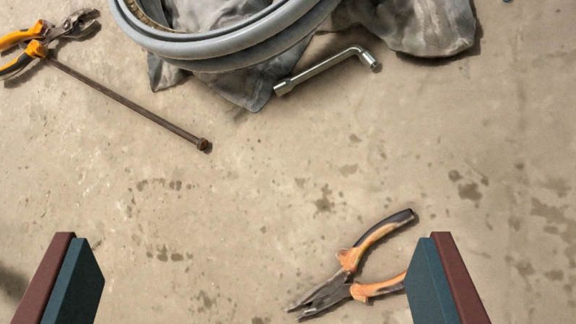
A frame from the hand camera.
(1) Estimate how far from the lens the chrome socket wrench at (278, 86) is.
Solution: 52 cm
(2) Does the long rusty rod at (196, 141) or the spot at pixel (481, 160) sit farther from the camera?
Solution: the long rusty rod at (196, 141)
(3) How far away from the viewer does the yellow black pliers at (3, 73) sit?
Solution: 68 cm
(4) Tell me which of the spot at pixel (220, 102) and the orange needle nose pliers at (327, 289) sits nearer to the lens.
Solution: the orange needle nose pliers at (327, 289)
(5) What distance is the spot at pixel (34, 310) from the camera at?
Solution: 9 cm
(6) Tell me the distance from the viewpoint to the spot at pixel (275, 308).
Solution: 51 cm
